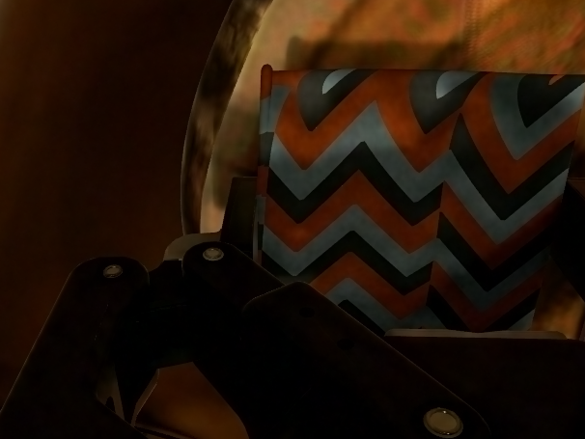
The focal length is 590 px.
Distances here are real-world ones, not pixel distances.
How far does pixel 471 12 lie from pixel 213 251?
0.093 metres

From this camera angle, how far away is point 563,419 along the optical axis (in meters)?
0.083

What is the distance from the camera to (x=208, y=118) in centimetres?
17.4

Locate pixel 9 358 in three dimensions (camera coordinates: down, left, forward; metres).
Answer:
(0.059, 0.120, 0.248)

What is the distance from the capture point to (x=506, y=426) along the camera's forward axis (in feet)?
0.268

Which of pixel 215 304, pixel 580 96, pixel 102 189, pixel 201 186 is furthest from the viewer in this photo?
pixel 102 189

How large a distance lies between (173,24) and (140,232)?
92mm

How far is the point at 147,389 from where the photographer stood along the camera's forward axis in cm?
11.6

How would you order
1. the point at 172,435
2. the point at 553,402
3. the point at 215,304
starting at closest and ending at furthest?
the point at 553,402
the point at 215,304
the point at 172,435

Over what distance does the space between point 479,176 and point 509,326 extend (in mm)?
49

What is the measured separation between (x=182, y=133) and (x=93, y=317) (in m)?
0.162

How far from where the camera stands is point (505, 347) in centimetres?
9.6

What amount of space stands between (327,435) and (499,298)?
9.7 cm

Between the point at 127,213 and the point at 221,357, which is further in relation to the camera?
the point at 127,213

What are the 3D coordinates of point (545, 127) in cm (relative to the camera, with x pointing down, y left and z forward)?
(-2.1, -5.9, 14.1)

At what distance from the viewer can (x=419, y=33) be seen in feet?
0.510

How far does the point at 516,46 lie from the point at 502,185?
0.133 ft

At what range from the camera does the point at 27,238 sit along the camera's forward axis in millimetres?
235

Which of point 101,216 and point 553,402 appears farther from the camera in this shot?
point 101,216

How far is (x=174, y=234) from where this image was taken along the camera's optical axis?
0.270 metres

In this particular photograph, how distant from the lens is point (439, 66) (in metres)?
0.160

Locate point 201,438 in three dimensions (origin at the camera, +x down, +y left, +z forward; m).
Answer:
(0.122, 0.051, 0.329)
